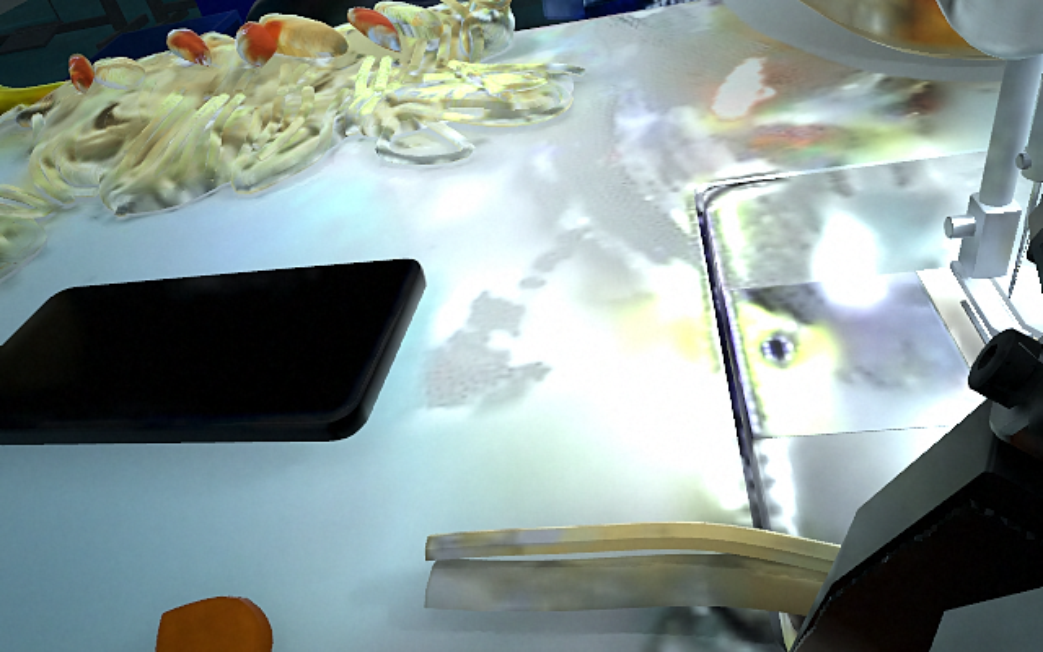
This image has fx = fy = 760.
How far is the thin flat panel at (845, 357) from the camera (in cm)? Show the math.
Physical size ≈ 5.4 cm
Edges: (738, 368), (954, 346)
Apparent size = √((954 − 738)² + (368 − 346)²) = 217 px
Distance = focal length × physical size ÷ apparent size = 760 × 5.4 ÷ 217 = 18.9 cm
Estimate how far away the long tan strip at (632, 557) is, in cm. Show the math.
Physical size ≈ 1.7 cm
Edges: (631, 607), (633, 521)
Apparent size = √((633 − 631)² + (607 − 521)²) = 86 px
Distance = focal length × physical size ÷ apparent size = 760 × 1.7 ÷ 86 = 15.0 cm
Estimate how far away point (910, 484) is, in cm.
7.4
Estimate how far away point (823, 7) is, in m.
0.306
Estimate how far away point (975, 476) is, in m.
0.061
